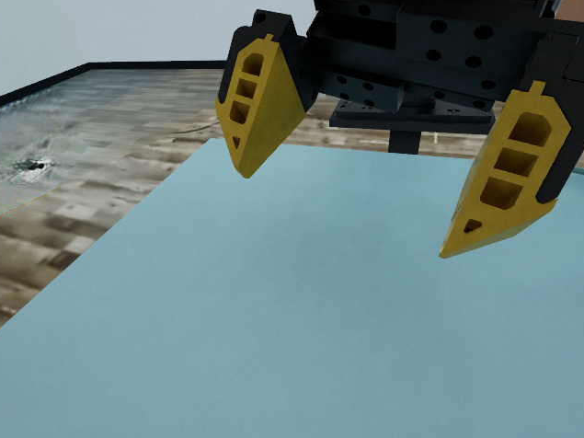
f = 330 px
The spot at 343,78 and the spot at 491,221: which one is nearer to the camera?
=> That would be the spot at 491,221.
What's the extra depth of the spot at 259,103 beyond the spot at 532,9?
=> Roughly 39mm.
Find the distance between the spot at 539,105 and the camera.
=> Roughly 112mm.
Which is closer to the camera if you compare the spot at 558,51 and the spot at 250,127?
=> The spot at 558,51 sits closer.
The spot at 491,221 to the spot at 532,9, how far?
=> Estimated: 75mm.
what's the real distance the spot at 343,78 to the spot at 558,51
=> Somewhere around 103mm.
